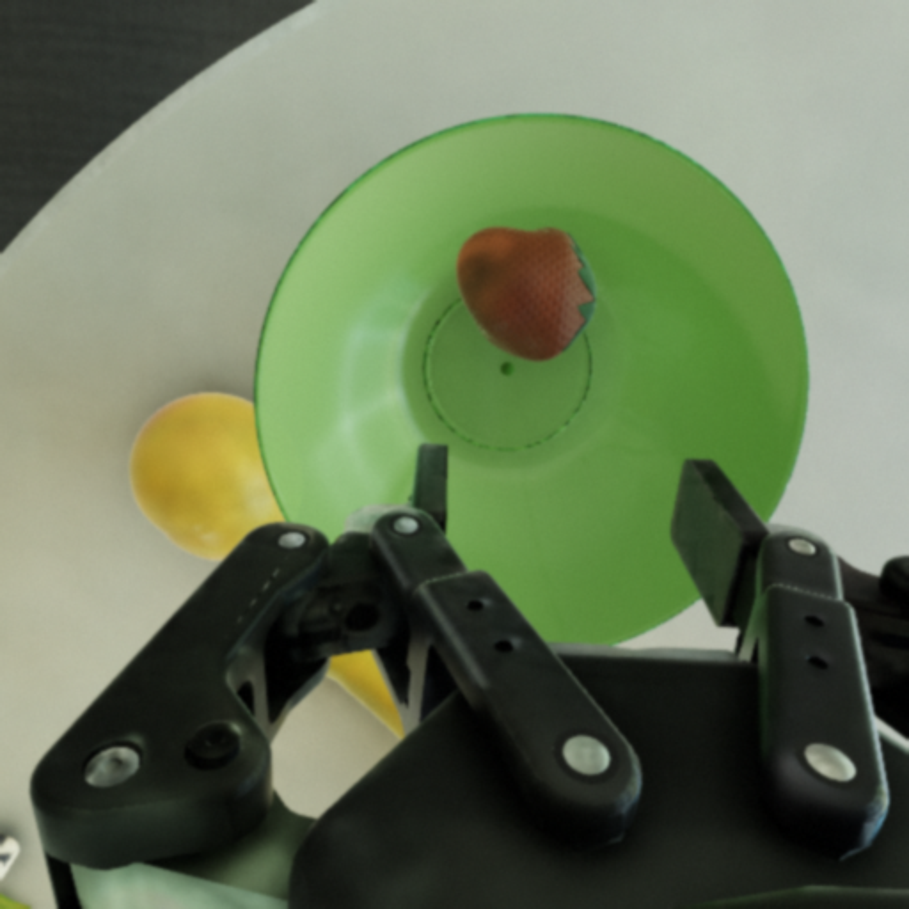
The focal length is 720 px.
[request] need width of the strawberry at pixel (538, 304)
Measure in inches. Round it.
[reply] 2 inches.
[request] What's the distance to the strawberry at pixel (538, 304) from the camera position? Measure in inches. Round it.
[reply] 9 inches.
